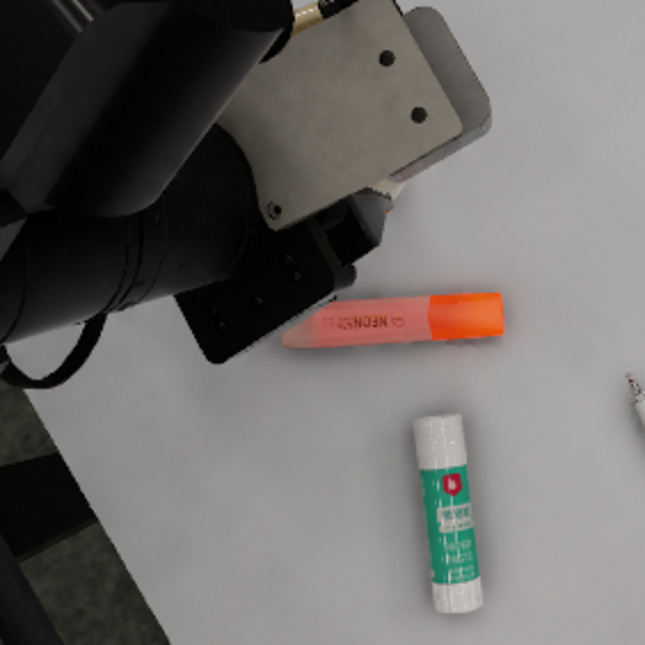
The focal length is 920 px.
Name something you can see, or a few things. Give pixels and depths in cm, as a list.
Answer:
- pink highlighter (369, 319): 48.3 cm

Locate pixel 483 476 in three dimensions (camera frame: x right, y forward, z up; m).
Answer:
(0.087, 0.491, -0.082)

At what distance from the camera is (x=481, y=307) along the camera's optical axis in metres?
0.481

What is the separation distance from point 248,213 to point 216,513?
250 mm

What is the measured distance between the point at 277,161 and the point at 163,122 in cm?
9.2

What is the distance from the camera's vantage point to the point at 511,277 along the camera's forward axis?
496 millimetres

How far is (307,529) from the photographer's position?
494mm

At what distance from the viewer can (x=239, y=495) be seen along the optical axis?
49.7 centimetres

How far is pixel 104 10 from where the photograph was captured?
0.159m

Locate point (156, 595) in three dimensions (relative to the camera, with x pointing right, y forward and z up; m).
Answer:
(-0.083, 0.496, -0.139)

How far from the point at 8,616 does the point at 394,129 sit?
0.344 metres

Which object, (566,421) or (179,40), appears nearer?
(179,40)

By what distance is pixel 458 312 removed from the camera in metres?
0.481

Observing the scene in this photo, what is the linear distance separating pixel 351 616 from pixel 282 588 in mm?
38

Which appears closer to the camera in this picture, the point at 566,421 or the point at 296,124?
the point at 296,124

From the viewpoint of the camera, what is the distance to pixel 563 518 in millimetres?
488

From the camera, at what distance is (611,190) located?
496mm

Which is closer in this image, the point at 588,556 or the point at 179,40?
the point at 179,40
